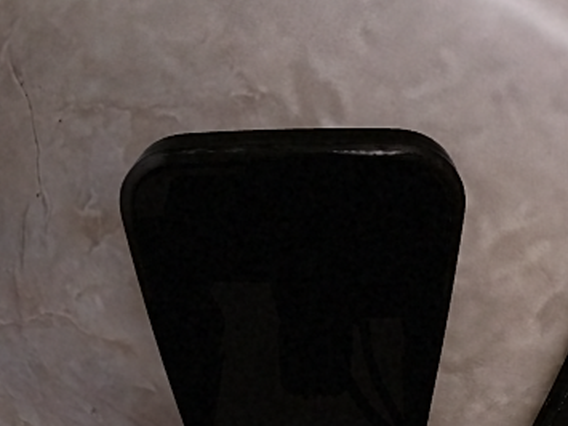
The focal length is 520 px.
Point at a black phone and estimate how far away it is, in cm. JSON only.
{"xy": [250, 258], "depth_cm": 11.6}
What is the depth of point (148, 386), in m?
0.238
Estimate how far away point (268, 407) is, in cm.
14.8
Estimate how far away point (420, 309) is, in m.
0.125
